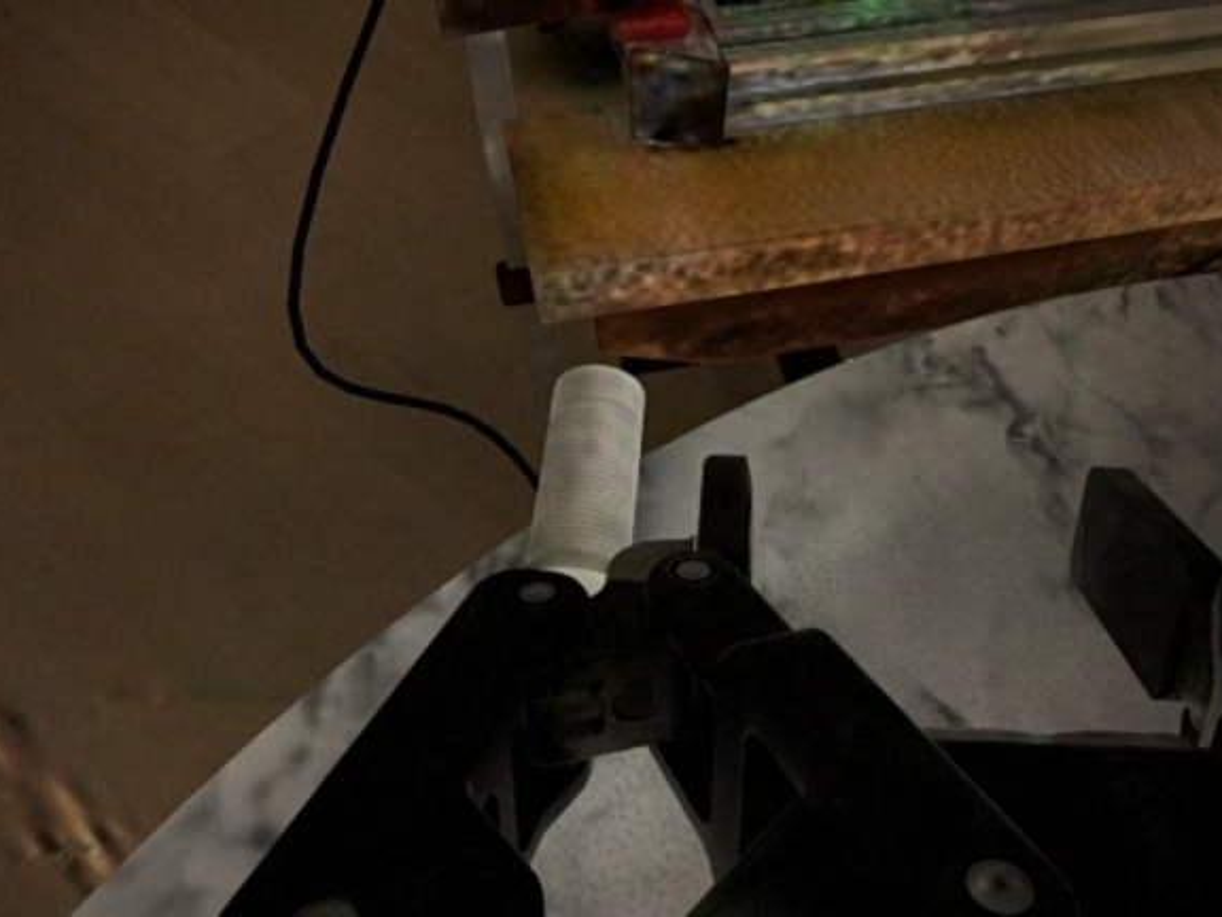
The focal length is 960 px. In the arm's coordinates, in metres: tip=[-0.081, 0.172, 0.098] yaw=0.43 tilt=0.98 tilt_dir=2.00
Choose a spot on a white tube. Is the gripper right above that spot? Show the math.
White tube: pixel (601, 521)
Going straight down, the gripper lands at: (825, 713)
Gap right in the image ≈ -0.063 m
Gap up in the image ≈ 0.042 m
Image right, in the arm's axes = (cos(yaw), sin(yaw)) = (cos(0.43), sin(0.43)) = (0.909, 0.417)
Image up, in the arm's axes = (-sin(yaw), cos(yaw)) = (-0.417, 0.909)
Move = gap right × image right + gap up × image up = -0.063 × (0.909, 0.417) + 0.042 × (-0.417, 0.909) = (-0.075, 0.012) m
Goal = tip + move = (-0.081, 0.172) + (-0.075, 0.012) = (-0.156, 0.184) m
Length of the move = √((-0.075)² + 0.012²) = 0.076 m
Lined up (within 0.02 m)? 0.076 ≥ 0.02, so no
